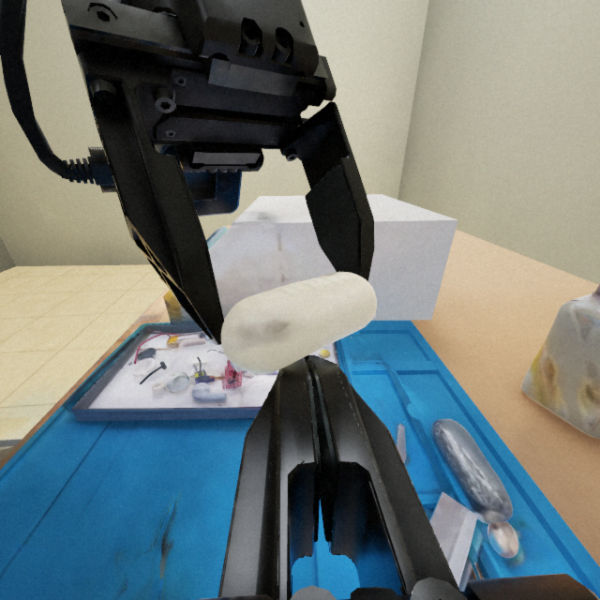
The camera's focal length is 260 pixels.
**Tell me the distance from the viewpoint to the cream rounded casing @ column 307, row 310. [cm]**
around 7.5 cm

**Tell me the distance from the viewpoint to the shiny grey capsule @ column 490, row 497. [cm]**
around 12.4 cm

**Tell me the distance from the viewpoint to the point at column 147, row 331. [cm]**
around 26.3 cm

